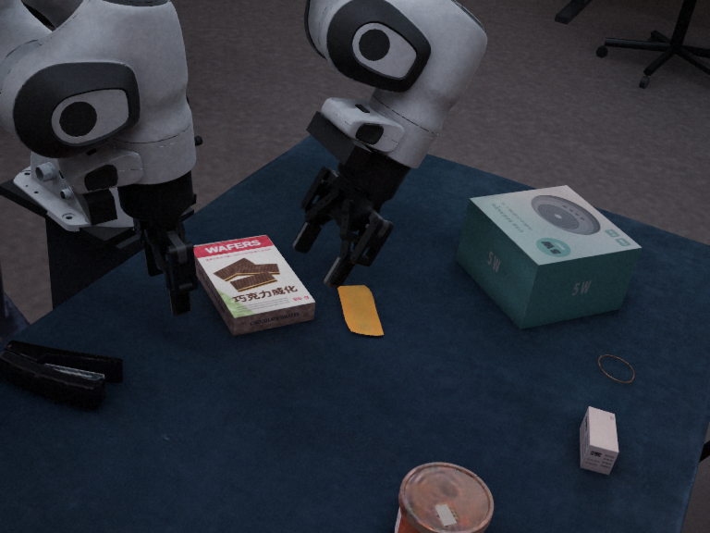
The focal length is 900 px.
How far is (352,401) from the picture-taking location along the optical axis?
3.146 feet

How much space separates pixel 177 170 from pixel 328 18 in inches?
9.18

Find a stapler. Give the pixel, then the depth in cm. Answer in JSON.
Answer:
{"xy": [79, 380], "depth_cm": 89.1}

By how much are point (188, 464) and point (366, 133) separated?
1.277 ft

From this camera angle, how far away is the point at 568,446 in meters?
0.940

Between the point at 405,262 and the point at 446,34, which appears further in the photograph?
the point at 405,262

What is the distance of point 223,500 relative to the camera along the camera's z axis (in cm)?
82.6

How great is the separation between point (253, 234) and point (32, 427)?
43.1 centimetres

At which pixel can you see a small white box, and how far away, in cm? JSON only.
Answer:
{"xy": [602, 456], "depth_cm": 90.2}

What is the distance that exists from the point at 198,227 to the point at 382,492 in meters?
0.504

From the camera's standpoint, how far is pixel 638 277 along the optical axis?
123.9cm

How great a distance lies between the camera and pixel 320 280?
113.9 cm

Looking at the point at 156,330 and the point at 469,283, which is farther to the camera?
the point at 469,283

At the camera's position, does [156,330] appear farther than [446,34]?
Yes

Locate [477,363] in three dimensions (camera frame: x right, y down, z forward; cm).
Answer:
(14.2, 11.2, 103.8)

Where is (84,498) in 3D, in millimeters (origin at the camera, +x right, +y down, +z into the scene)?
(-243, 208, 808)

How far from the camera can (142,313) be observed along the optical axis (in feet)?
3.416

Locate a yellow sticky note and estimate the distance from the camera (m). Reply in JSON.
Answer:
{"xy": [357, 314], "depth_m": 1.085}

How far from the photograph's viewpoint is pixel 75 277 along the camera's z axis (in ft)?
4.039

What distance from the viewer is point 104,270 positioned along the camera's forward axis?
46.76 inches
